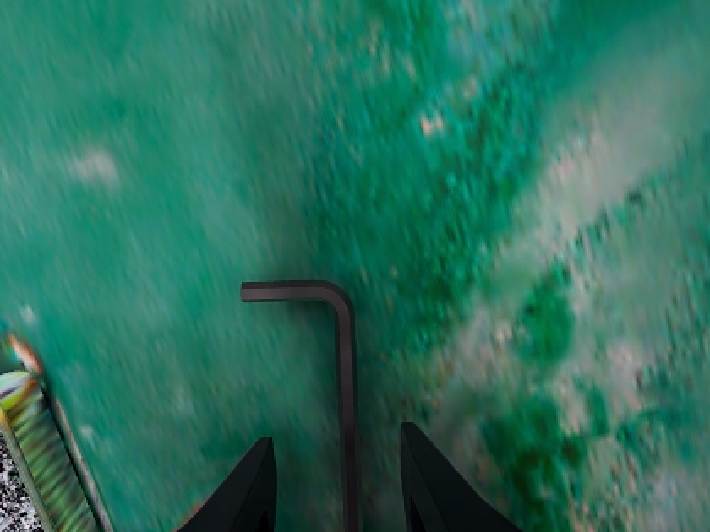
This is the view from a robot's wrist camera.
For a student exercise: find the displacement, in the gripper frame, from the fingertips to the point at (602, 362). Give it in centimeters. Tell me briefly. 6.8 centimeters to the right, 1.1 centimeters up and 2.2 centimeters forward.
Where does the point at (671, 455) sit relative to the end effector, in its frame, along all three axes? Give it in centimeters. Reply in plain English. 8.8 centimeters to the right, 1.3 centimeters down and 1.5 centimeters forward to reach the point at (671, 455).
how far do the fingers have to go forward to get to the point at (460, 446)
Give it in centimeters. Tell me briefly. Estimated 1.7 centimeters.
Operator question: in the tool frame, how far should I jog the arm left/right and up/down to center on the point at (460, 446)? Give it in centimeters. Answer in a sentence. Move the gripper 3.4 centimeters to the right and 1.4 centimeters down.
